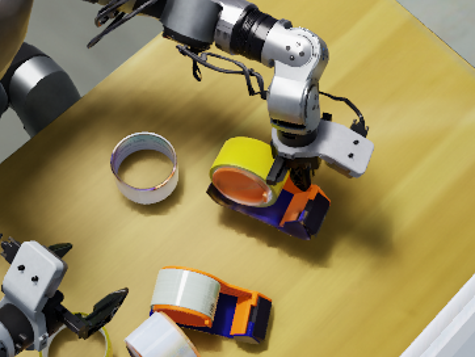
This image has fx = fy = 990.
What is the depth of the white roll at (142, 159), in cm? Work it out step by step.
Actual size ≈ 9.4 cm
Edge pixels: (135, 134), (155, 202)
Apparent size = √((155 − 135)² + (202 − 134)²) = 71 px
Depth = focal length × actual size ÷ apparent size = 990 × 9.4 ÷ 71 = 131.1 cm
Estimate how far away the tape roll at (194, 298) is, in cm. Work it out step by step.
Actual size ≈ 7.8 cm
Edge pixels: (155, 287), (217, 299)
Apparent size = √((217 − 155)² + (299 − 287)²) = 63 px
Depth = focal length × actual size ÷ apparent size = 990 × 7.8 ÷ 63 = 122.6 cm
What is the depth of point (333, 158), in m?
1.16
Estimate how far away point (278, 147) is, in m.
1.18
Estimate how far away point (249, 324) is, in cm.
122.6
